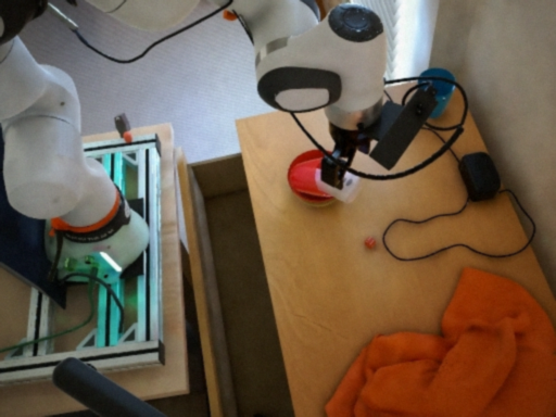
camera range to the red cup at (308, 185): 1152 mm
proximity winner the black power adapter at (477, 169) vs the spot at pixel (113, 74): The black power adapter at (477, 169)
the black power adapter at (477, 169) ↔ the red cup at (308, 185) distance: 328 mm
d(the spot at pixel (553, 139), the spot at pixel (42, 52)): 2214 mm
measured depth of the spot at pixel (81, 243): 1104 mm
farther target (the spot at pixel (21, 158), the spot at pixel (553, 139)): The spot at pixel (553, 139)
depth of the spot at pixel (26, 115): 881 mm
